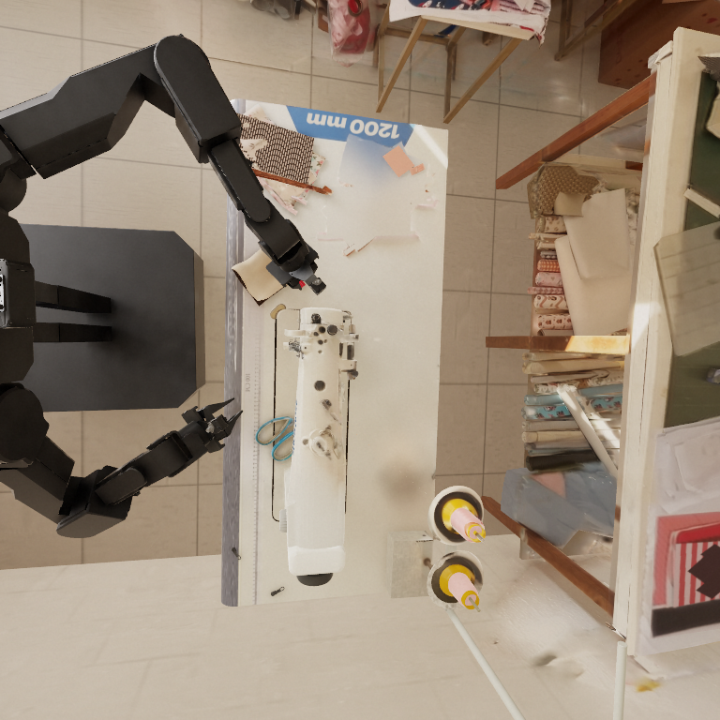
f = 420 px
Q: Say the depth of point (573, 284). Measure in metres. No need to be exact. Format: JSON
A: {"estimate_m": 1.6}
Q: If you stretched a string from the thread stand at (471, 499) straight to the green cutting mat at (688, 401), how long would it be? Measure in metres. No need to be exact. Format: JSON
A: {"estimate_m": 0.7}
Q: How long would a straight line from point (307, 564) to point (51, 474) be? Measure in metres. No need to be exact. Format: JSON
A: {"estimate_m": 0.5}
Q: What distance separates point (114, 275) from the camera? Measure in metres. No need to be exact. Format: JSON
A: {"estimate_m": 1.4}
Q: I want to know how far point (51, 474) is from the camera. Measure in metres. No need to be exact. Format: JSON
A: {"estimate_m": 0.8}
